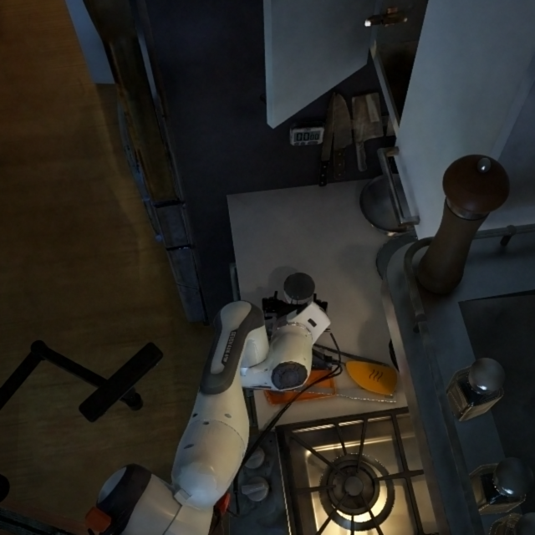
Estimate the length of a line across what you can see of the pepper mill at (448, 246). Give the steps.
Physical span ≈ 4.2 cm
Opposite edges: (432, 240), (468, 255)
Span in the image = √((468 - 432)² + (255 - 240)²) = 39 px
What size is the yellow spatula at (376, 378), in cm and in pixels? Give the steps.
Physical span ≈ 11.5 cm
Opposite edges: (347, 371), (396, 383)
Span in the image = √((396 - 347)² + (383 - 371)²) = 50 px
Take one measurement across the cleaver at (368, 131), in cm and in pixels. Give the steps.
Physical span ≈ 7.4 cm
Opposite edges: (353, 133), (382, 130)
Span in the image = √((382 - 353)² + (133 - 130)²) = 29 px
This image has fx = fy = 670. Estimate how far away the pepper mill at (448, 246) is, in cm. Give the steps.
Depth = focal length × physical span / span in the image = 670 × 4.2 / 39 = 72.2 cm
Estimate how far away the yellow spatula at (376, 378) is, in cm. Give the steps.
Depth = focal length × physical span / span in the image = 670 × 11.5 / 50 = 154.1 cm
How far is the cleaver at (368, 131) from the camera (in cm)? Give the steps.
Depth = focal length × physical span / span in the image = 670 × 7.4 / 29 = 171.0 cm
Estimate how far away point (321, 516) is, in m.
1.480
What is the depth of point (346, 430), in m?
1.540
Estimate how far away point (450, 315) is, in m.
0.790
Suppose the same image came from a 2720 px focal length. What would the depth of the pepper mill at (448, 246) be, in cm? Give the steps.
Depth = focal length × physical span / span in the image = 2720 × 4.2 / 39 = 292.9 cm
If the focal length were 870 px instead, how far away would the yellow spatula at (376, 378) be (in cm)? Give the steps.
Depth = focal length × physical span / span in the image = 870 × 11.5 / 50 = 200.1 cm
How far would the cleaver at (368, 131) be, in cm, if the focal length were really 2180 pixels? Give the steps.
Depth = focal length × physical span / span in the image = 2180 × 7.4 / 29 = 556.3 cm
